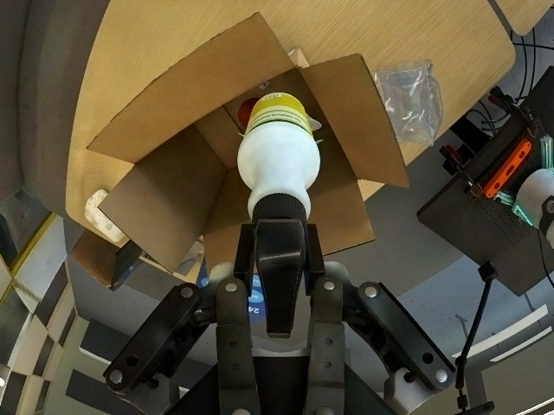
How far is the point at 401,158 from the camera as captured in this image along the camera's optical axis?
0.301m

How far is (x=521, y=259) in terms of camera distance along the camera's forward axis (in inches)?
30.04

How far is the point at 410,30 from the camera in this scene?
442 mm

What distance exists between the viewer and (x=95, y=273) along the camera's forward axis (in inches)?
49.79

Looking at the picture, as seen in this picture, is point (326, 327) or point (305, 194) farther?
point (305, 194)

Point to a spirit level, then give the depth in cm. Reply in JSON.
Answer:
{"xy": [520, 148], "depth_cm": 43.5}

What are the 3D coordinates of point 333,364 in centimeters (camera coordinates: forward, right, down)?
(7.6, 1.9, 5.3)

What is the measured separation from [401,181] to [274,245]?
0.955 ft

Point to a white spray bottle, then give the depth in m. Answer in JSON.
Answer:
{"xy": [290, 168], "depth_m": 0.172}

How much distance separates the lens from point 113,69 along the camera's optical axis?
20.82 inches

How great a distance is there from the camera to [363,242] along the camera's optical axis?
0.385 metres

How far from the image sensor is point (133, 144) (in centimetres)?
36.7

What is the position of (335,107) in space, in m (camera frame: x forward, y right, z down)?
(0.317, 0.076, -0.130)

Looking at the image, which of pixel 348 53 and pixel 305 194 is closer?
pixel 305 194

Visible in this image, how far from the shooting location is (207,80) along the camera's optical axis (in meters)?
0.292

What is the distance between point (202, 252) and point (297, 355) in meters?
0.935

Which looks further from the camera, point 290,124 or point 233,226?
point 233,226

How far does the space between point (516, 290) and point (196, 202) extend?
5.215ft
